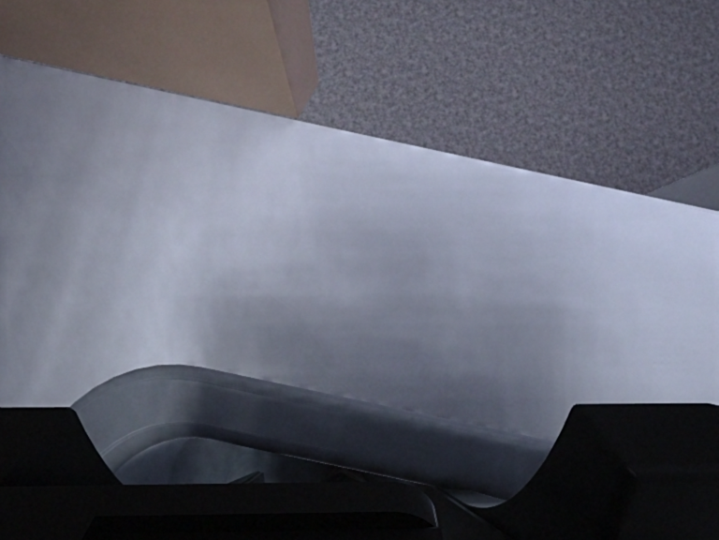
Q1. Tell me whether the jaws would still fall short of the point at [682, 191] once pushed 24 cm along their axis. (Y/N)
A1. N

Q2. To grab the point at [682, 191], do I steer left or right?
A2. right

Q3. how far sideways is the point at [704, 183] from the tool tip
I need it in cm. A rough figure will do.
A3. 25 cm to the right

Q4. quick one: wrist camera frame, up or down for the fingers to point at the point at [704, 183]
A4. up

